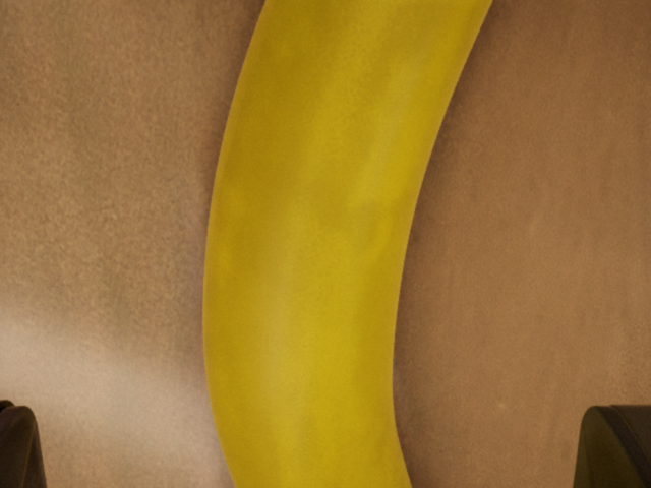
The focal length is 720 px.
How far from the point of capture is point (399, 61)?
0.10m

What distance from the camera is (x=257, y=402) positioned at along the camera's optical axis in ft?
0.38

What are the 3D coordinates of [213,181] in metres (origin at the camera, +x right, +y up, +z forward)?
(-0.022, 0.012, 0.143)

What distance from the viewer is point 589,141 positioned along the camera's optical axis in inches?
5.50

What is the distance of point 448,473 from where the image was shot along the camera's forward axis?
6.49 inches

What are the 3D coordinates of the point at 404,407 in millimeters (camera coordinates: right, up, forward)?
(18, -36, 159)

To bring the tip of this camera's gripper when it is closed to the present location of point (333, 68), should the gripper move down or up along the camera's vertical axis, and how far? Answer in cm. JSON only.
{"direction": "up", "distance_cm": 4.7}

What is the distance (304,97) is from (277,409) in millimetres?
50

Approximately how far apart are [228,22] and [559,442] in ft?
0.38

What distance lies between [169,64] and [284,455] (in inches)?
2.94

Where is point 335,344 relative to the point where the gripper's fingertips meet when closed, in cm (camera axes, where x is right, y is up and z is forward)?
(0.3, 0.7, 2.6)

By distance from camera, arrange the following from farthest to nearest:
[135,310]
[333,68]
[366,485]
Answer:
[135,310]
[366,485]
[333,68]

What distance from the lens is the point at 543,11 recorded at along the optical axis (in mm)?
132

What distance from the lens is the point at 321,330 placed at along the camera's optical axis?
111 millimetres

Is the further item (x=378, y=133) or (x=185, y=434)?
(x=185, y=434)

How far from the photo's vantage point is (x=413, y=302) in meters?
0.15

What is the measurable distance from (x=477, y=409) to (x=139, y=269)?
3.13 inches

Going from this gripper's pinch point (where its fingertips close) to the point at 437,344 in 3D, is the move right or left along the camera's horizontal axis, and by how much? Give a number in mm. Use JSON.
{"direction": "right", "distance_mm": 26}

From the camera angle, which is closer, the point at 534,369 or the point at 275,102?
the point at 275,102

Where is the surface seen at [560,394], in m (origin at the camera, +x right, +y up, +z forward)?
(0.052, -0.033, 0.158)

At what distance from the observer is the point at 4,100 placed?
0.14 meters

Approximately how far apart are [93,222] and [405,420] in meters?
0.08

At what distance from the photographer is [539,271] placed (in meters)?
0.15

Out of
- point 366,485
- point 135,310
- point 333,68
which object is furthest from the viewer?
point 135,310

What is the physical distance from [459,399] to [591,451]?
0.08 meters

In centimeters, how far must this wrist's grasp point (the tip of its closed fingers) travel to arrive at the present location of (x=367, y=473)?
4.6

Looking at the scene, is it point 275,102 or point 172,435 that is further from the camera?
point 172,435
